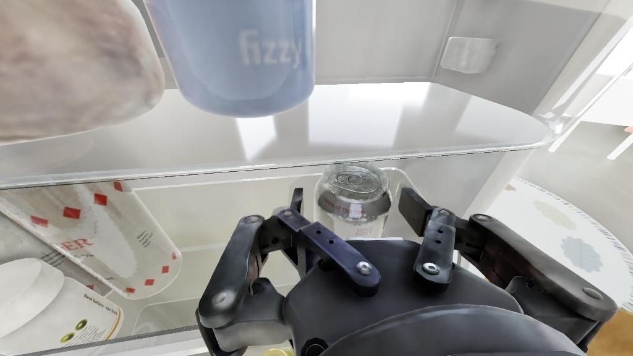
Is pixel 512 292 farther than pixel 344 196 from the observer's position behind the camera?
No

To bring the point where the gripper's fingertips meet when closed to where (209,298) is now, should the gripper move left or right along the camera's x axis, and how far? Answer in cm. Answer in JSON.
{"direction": "left", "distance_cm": 6.5}

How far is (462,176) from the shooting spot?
14.1 cm

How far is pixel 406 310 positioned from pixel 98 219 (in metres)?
0.20

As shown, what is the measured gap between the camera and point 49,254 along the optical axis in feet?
0.49

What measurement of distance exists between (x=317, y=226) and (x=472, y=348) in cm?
6.9

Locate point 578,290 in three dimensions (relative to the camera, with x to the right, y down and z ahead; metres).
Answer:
(0.092, 0.040, 0.069)

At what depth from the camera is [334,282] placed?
0.247 feet

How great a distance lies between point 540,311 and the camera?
0.224 ft

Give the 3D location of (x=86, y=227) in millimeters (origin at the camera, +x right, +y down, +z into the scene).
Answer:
(-157, 34, 133)

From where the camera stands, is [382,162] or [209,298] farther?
[382,162]

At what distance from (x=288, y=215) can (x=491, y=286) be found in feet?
0.31

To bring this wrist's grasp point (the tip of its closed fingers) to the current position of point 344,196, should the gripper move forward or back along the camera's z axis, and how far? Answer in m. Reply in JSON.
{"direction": "back", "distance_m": 0.027}

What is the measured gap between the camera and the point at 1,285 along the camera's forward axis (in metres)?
0.12

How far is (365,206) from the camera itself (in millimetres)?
140

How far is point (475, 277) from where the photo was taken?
0.08m

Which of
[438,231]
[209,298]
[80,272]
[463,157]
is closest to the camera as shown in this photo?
[209,298]

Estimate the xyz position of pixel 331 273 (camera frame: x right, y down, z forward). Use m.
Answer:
(0.006, 0.039, 0.079)

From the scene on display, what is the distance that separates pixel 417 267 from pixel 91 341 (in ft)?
0.82

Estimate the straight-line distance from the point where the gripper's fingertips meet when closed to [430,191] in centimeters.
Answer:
7.3

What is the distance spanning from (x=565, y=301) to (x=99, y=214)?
0.818 ft

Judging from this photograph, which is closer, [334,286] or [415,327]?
[415,327]

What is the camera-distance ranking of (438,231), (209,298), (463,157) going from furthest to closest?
(463,157)
(438,231)
(209,298)

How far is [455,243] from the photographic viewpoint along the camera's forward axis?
0.379 feet

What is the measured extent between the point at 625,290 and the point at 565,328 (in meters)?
1.95

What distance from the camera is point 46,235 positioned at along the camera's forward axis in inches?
4.95

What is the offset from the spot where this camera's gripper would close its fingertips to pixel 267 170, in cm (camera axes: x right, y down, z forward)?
(-8.0, -2.0, 3.1)
